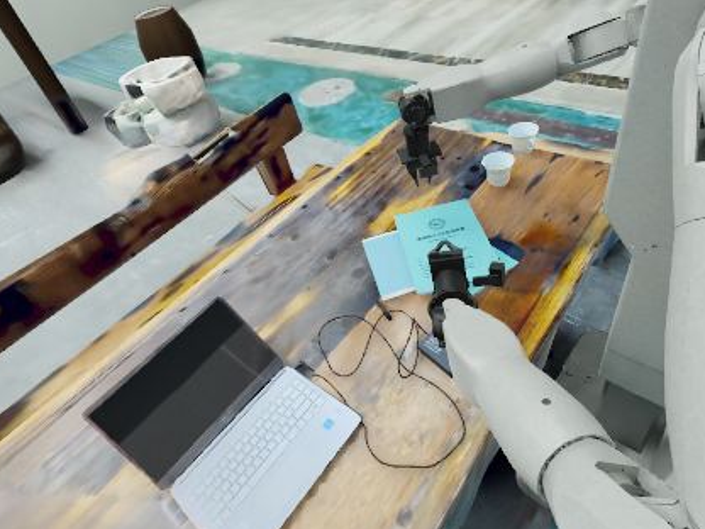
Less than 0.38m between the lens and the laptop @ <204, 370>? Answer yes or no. no
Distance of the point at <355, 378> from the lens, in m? 0.955m
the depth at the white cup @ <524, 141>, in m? 1.311m
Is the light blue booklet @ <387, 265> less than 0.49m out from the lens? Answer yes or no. no
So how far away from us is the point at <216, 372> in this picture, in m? 0.944m
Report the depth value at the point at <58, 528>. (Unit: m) 0.875m
